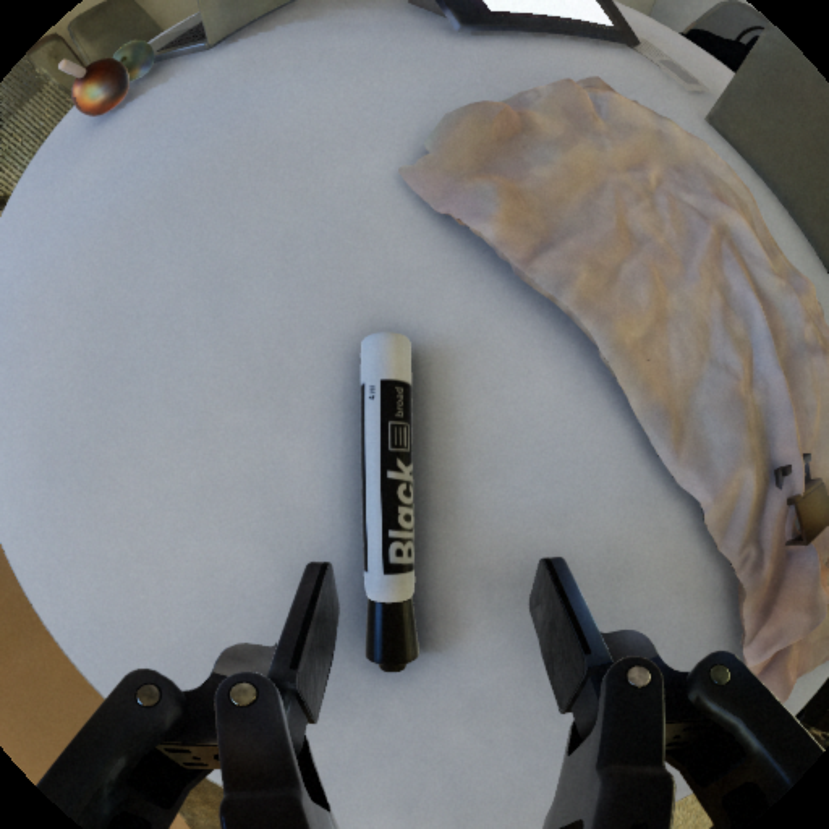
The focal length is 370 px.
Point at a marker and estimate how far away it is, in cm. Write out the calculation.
Pixel: (384, 389)
Opposite edges: (361, 467), (412, 467)
Size in the image = 412 − 361 = 51 px
True size ≈ 1.7 cm
Depth = focal length × true size / size in the image = 370 × 1.7 / 51 = 12.3 cm
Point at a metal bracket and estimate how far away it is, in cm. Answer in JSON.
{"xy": [811, 501], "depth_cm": 10.6}
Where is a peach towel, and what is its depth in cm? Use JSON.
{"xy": [604, 201], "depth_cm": 15.9}
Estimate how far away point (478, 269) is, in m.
0.152
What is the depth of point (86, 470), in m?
0.127
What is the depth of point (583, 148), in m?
0.161
